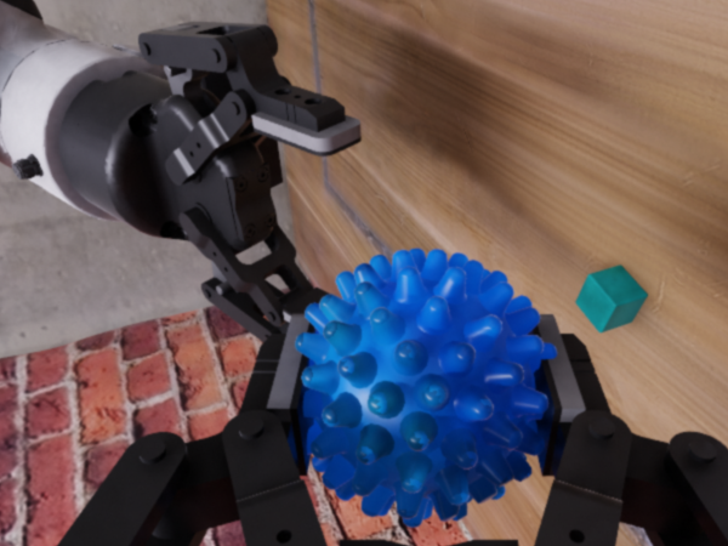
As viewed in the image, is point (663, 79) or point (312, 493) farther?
point (312, 493)

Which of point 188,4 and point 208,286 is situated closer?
point 208,286

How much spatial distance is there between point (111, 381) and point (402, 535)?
52.1cm

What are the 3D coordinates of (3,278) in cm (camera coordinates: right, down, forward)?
(-58.3, 1.1, 105.8)

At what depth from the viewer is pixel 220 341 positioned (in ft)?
3.394

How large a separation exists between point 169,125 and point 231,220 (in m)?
0.049

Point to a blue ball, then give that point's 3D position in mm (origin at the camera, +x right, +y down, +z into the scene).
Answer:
(456, 387), at (19, 24, 127)

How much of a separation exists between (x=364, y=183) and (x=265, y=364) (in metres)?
0.622

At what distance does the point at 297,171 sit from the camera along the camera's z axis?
1.049 m

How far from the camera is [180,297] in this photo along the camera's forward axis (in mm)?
1193

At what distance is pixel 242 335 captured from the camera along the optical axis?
3.431 ft

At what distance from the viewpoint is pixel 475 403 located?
0.123 metres

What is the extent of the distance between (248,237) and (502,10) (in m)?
0.253

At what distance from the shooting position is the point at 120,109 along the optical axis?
11.54 inches

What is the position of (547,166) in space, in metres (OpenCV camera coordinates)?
(0.124, -0.071, 0.414)

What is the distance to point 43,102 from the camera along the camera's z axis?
1.026ft

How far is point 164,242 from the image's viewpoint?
112.4 centimetres

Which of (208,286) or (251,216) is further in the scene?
(208,286)
